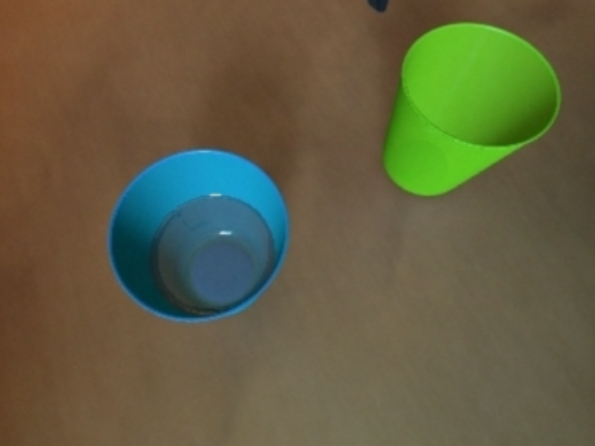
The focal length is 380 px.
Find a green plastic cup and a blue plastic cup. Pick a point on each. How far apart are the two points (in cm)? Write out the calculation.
Green plastic cup: pixel (453, 125), depth ≈ 26.1 cm
Blue plastic cup: pixel (193, 236), depth ≈ 20.3 cm
Difference across the image ≈ 18.1 cm
Depth difference = 26.1 − 20.3 = 5.8 cm
Total distance = √(difference across the image² + depth difference²) = √(18.1² + 5.8²) = 19.0 cm
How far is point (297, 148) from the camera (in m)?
0.273
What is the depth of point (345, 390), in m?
0.216
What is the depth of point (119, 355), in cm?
22.3
